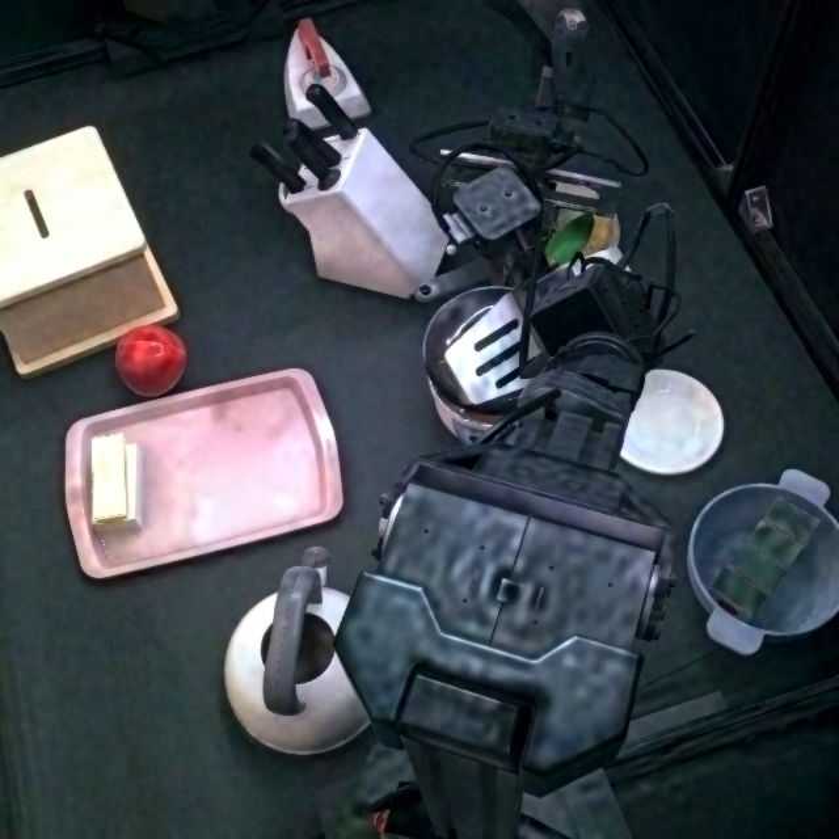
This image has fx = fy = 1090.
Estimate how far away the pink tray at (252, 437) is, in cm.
90.0
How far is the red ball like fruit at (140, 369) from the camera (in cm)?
90.8
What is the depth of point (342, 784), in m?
0.76
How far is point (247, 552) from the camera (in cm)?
88.6
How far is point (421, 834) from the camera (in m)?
0.57
